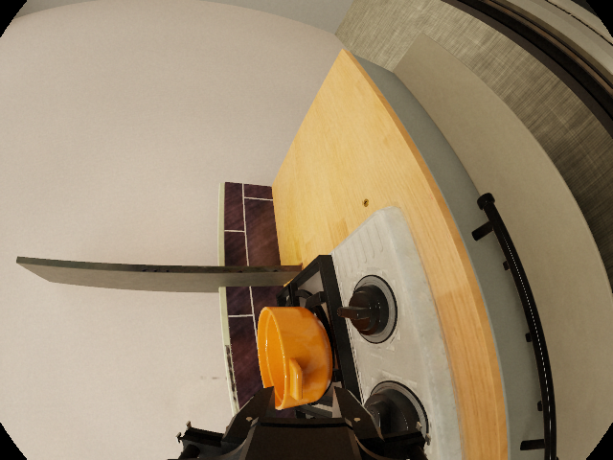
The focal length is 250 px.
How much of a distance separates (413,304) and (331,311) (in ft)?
0.252

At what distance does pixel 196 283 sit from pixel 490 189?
0.359 meters

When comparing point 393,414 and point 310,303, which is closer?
point 393,414

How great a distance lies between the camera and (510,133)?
152 millimetres

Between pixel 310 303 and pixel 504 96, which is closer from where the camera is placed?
pixel 310 303

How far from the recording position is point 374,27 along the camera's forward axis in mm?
1229

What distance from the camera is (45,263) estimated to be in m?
0.192

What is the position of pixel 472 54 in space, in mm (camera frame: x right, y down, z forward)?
(675, -714, 673)

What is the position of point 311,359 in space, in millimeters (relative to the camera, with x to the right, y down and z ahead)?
(4, 92, 161)

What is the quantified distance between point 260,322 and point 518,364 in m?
0.221

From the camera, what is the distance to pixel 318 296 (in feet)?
0.677

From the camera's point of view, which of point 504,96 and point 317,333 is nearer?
point 317,333

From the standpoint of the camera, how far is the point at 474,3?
0.338 ft

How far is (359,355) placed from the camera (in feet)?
0.579

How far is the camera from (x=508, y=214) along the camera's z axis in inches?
6.25

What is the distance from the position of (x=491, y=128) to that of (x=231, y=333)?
0.391 metres

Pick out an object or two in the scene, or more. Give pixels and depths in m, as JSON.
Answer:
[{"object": "orange pot", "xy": [307, 378], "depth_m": 0.156}]

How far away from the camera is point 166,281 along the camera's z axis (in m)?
0.293
